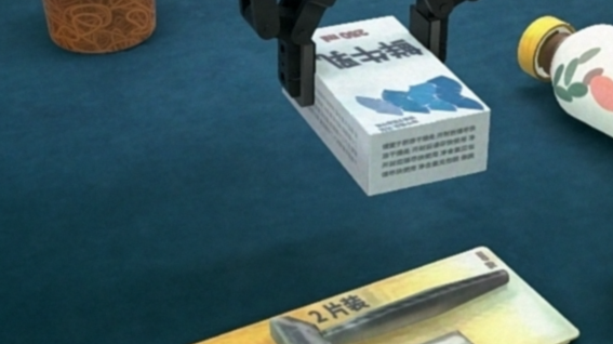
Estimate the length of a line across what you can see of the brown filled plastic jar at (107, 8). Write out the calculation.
Actual size ≈ 7.9 cm
Opposite edges: (45, 15), (155, 4)
Size in the image = √((155 - 45)² + (15 - 4)²) = 111 px
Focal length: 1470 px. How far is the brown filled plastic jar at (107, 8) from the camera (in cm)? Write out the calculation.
Depth = focal length · actual size / size in the image = 1470 · 7.9 / 111 = 104.6 cm
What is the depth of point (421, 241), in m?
0.838
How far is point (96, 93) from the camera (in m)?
1.003
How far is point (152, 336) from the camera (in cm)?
76.7
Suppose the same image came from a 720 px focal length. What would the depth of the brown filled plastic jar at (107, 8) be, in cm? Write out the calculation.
Depth = focal length · actual size / size in the image = 720 · 7.9 / 111 = 51.2 cm
